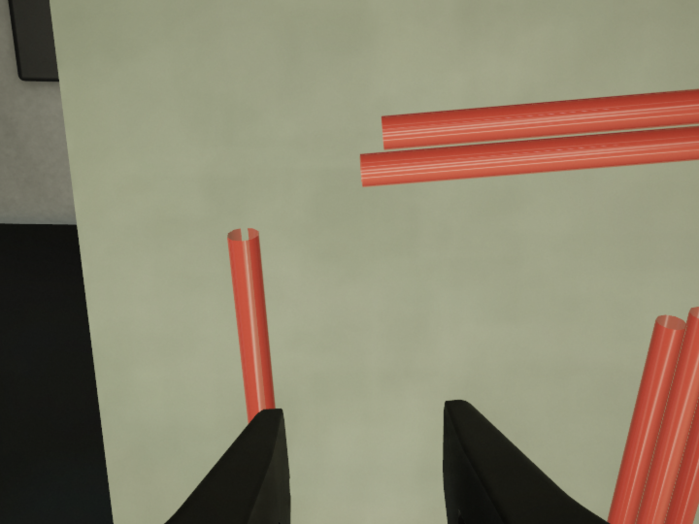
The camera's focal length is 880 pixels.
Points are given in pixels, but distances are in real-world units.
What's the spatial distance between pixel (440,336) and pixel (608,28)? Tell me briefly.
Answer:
Estimated: 6.2 cm.
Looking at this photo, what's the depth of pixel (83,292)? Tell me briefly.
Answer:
That's 100.4 cm.
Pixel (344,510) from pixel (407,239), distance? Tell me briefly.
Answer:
Estimated: 6.3 cm.
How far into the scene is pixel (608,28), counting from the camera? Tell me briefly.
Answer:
Its depth is about 14.0 cm.
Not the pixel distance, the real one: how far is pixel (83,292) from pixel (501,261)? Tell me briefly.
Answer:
91.0 cm or so.
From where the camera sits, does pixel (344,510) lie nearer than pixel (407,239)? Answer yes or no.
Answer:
No
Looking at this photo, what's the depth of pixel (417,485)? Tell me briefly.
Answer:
17.9 cm or so.
